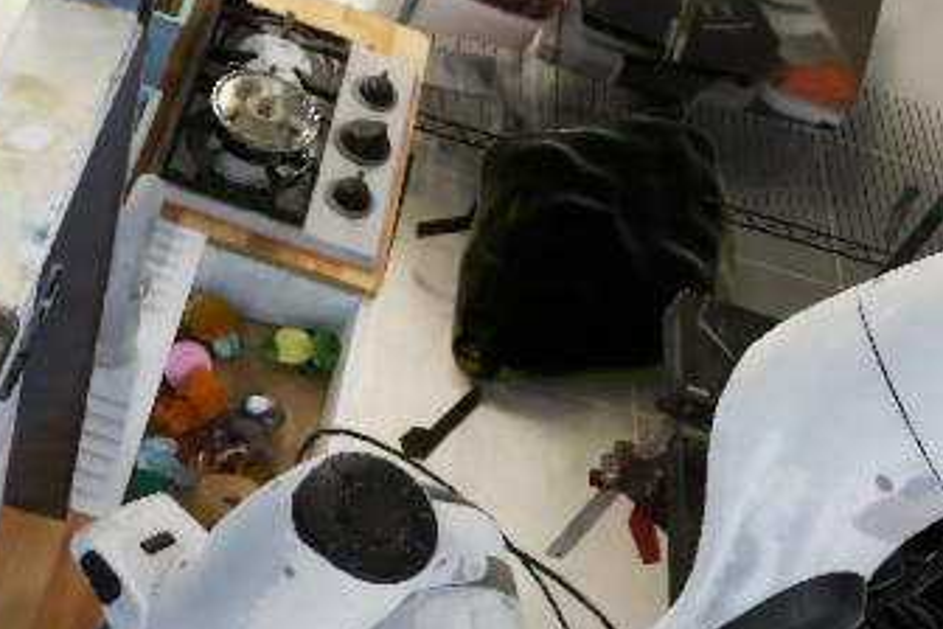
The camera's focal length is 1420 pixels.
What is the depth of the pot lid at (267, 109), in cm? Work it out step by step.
True span: about 9.8 cm
Endpoints: (213, 109), (316, 109)
Span in pixels = 316 - 213 = 103 px
Distance = focal length * true span / span in pixels = 1420 * 9.8 / 103 = 135.1 cm
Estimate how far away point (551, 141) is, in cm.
220.9
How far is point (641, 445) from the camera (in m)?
1.134
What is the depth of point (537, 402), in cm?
206.7
